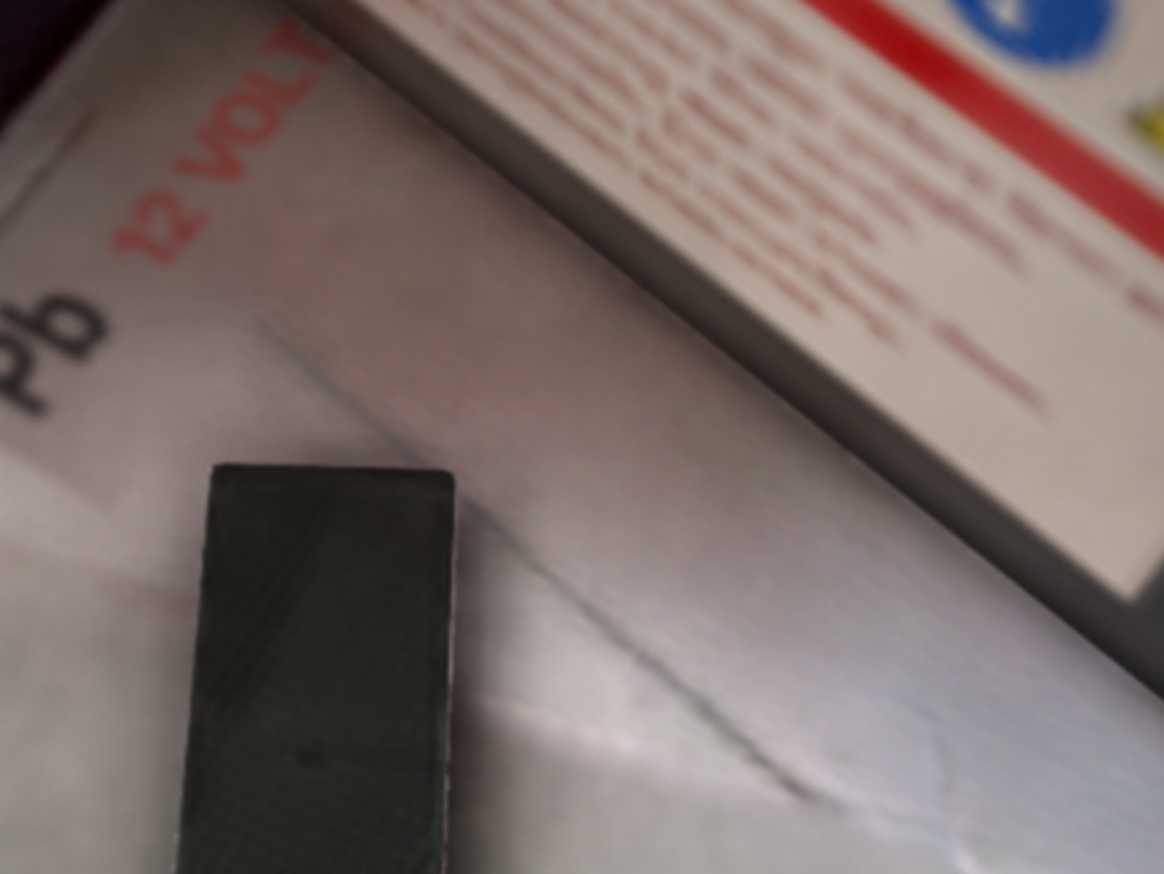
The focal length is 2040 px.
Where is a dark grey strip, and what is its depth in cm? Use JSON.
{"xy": [314, 627], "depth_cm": 13.0}
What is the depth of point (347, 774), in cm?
12.6
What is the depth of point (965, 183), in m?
0.112
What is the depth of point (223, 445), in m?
0.142
